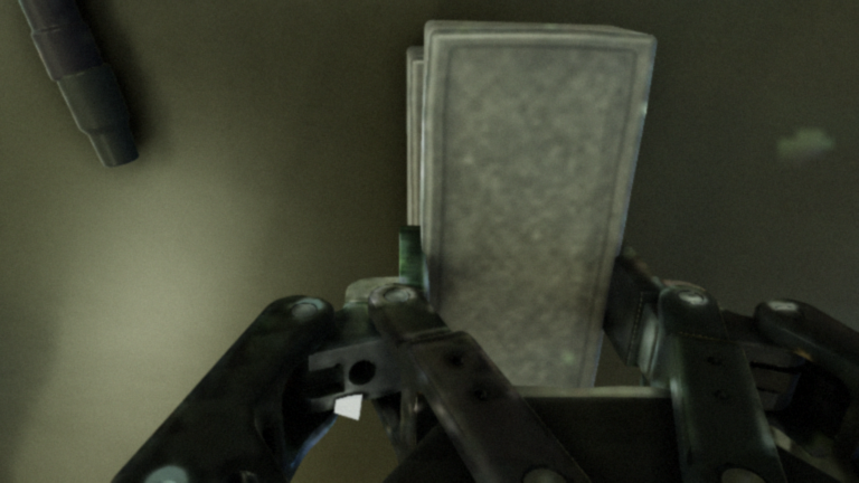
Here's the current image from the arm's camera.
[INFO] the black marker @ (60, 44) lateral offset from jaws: Left 0.134m.
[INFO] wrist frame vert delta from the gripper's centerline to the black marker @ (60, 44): Up 0.055m.
